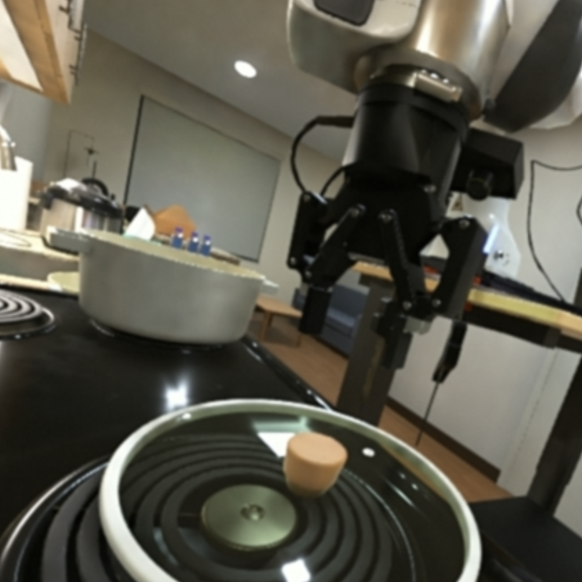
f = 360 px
Input: Give me the range from the camera to the glass lid near x=390, y=564. No need to be exact.
Output: About 0.17 m
Input: Which is further off, the white pot near x=199, y=292 or point x=550, y=509?
Output: Point x=550, y=509
Input: Please tell me the depth of point x=96, y=310 as seen from the camera. No need to be exact.
Output: About 0.52 m
Input: Depth estimate for point x=53, y=43, please. No need to be exact.
Output: About 1.27 m
Input: Give an estimate of the distance between the white pot near x=199, y=292 and the glass lid near x=390, y=564. No need to be exact.
Output: About 0.40 m
Input: Please report the distance between the lens and point x=394, y=360. No need to be exact.
Output: About 0.22 m
Input: distance from camera to point x=503, y=560? No need to be exact.
Output: About 0.19 m
Input: Could you check which is nearer to the camera, point x=506, y=148 or point x=358, y=24?
Output: Point x=358, y=24
